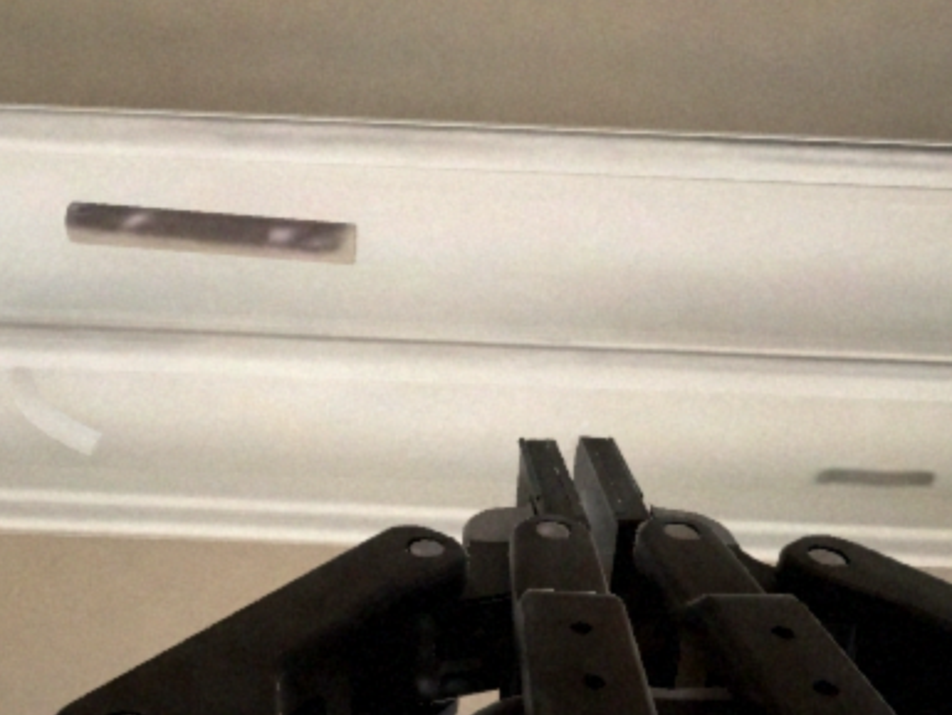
Estimate the gripper-frame move that brings the fingertips to the loose plastic shaving at (x=28, y=387). Left 4.8 in, up 0.3 in, forward 1.6 in.
